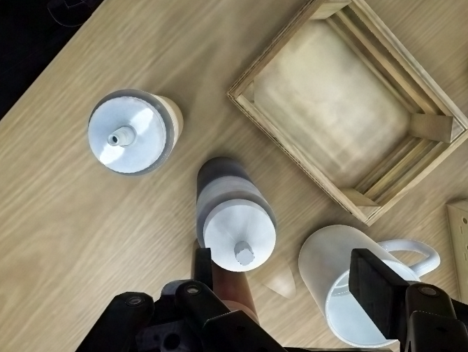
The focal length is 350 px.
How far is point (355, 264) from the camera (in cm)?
15.4
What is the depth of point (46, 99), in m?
0.32
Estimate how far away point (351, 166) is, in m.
0.33
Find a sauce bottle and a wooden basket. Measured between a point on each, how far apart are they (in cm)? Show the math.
Sauce bottle: at (218, 187), depth ~ 21.8 cm
Wooden basket: at (374, 103), depth ~ 31.9 cm
Difference across the image ~ 16.9 cm
Depth difference = 31.9 - 21.8 = 10.1 cm
Distance = sqrt(difference across the image**2 + depth difference**2) = sqrt(16.9**2 + 10.1**2) = 19.7 cm
